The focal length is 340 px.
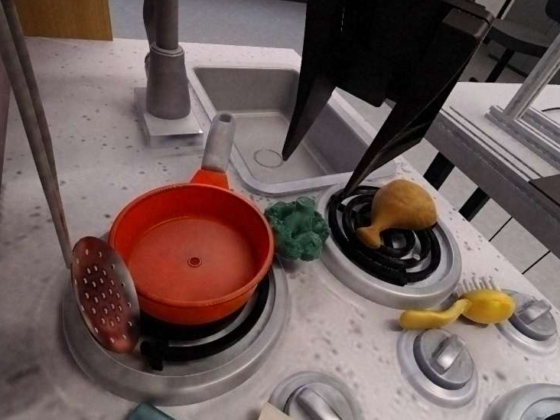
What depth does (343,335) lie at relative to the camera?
0.223 meters

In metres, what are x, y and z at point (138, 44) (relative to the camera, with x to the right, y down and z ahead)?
(-0.192, -0.223, 0.466)

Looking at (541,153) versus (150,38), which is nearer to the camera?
(150,38)

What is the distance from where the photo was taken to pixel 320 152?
18.81 inches

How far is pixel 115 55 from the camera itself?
431 mm

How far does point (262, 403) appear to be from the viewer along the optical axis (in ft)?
0.605

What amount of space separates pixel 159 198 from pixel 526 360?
0.909 ft

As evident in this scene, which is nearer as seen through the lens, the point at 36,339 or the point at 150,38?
the point at 36,339

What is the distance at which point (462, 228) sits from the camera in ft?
1.088

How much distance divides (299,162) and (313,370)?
12.17 inches

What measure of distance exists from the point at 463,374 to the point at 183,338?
0.557ft

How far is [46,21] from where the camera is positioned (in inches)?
16.29

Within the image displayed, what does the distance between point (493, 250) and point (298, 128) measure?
22.3 cm

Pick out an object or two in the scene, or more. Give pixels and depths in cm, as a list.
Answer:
- orange pot (177,275): 20.4 cm
- green broccoli (309,236): 23.1 cm
- skimmer (20,67): 6.2 cm
- stove knob (534,327): 24.6 cm
- drumstick (410,197): 26.0 cm
- yellow brush (486,307): 23.7 cm

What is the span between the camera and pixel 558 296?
1.171m

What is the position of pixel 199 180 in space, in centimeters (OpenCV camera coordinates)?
(-5.4, -1.9, 22.8)

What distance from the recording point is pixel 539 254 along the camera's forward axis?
1315mm

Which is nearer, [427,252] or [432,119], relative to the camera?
[432,119]
